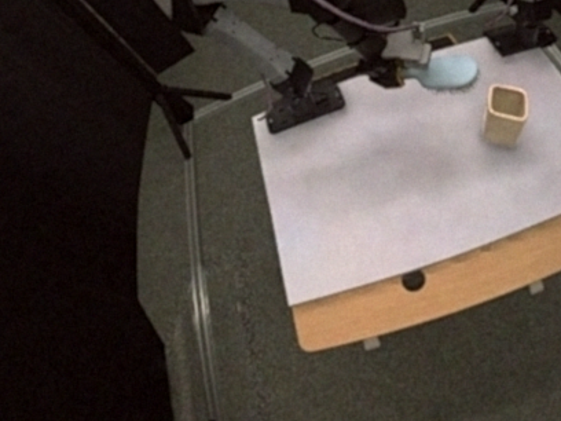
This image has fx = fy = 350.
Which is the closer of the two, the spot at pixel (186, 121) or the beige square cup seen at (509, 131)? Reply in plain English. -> Comparing the spot at pixel (186, 121) with the beige square cup seen at (509, 131), the nearer to the camera is the beige square cup seen at (509, 131).
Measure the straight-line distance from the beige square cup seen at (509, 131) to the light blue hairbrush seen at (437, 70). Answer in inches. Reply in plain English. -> The distance of the beige square cup seen at (509, 131) from the light blue hairbrush seen at (437, 70) is about 7.9 inches.
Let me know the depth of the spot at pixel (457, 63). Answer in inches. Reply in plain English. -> From the lens, the spot at pixel (457, 63) is about 19.5 inches away.
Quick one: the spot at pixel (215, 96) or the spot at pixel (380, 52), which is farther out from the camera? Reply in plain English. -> Of the pair the spot at pixel (380, 52) and the spot at pixel (215, 96), the one farther out is the spot at pixel (215, 96).
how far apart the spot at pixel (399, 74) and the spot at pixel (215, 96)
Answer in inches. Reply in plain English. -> The actual distance between the spot at pixel (399, 74) and the spot at pixel (215, 96) is close to 57.0 inches.
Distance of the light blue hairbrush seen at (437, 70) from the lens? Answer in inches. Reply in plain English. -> The distance between the lens and the light blue hairbrush seen at (437, 70) is 20.5 inches.
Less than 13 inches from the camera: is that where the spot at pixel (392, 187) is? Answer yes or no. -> No
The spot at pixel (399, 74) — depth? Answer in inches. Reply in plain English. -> The depth at the spot at pixel (399, 74) is 22.2 inches.
